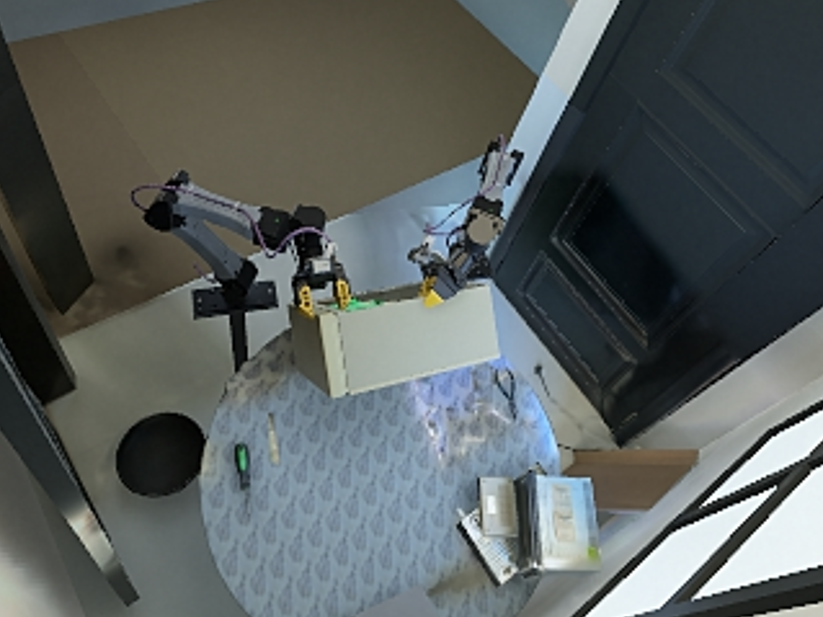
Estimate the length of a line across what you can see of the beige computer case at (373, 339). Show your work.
Physical size ~ 48.6 cm
Edges: (294, 353), (495, 319)
Size in the image = sqrt((495 - 294)**2 + (353 - 319)**2) = 204 px
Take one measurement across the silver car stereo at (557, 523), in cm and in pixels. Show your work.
Physical size ~ 16.9 cm
Edges: (519, 526), (595, 522)
Size in the image = sqrt((595 - 519)**2 + (526 - 522)**2) = 76 px
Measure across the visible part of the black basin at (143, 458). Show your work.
Physical size ~ 25.9 cm
Edges: (161, 413), (161, 498)
Size in the image = 498 - 413 = 85 px
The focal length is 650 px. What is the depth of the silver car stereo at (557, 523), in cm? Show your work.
Depth = focal length * physical size / size in the image = 650 * 16.9 / 76 = 144.5 cm
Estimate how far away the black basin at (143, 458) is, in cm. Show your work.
Depth = focal length * physical size / size in the image = 650 * 25.9 / 85 = 198.1 cm
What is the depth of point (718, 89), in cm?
161.1
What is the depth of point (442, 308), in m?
1.401
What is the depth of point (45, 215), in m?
1.911
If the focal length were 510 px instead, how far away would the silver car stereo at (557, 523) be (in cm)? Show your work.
Depth = focal length * physical size / size in the image = 510 * 16.9 / 76 = 113.4 cm
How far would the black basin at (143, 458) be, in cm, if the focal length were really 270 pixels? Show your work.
Depth = focal length * physical size / size in the image = 270 * 25.9 / 85 = 82.3 cm
